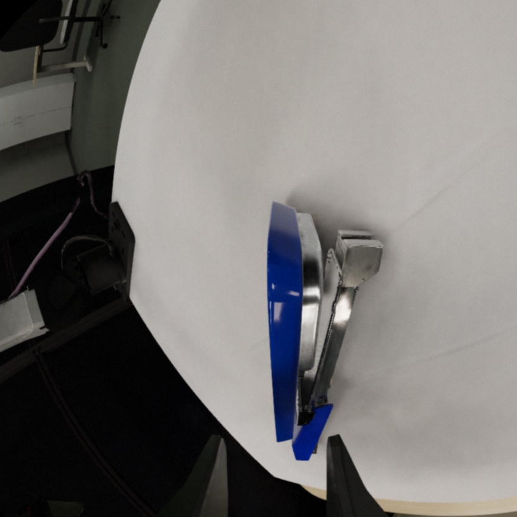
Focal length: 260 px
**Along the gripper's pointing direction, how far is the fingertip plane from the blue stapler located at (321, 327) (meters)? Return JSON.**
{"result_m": 0.035}

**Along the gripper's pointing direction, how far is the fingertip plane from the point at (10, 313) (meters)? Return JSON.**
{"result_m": 0.096}

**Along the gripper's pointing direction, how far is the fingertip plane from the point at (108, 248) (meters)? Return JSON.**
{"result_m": 0.235}

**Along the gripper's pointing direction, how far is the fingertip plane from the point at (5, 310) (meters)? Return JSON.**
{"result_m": 0.093}

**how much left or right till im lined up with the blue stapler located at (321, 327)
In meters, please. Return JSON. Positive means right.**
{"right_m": 0.019}

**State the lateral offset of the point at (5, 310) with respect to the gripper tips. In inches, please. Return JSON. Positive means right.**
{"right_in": -13.8}

